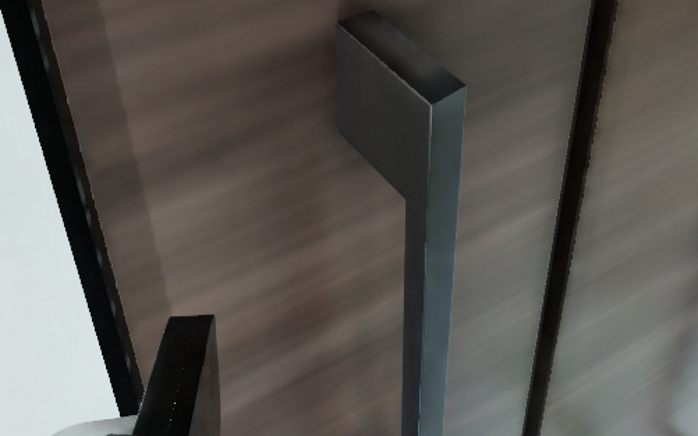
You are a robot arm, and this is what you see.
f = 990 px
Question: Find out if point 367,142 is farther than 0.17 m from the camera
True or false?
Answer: True

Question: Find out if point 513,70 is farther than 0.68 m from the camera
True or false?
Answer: False

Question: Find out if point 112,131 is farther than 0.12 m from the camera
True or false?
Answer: True

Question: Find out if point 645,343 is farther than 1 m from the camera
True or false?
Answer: False

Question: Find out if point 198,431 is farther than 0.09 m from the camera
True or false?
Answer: True

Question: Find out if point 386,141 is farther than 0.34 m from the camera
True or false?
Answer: False

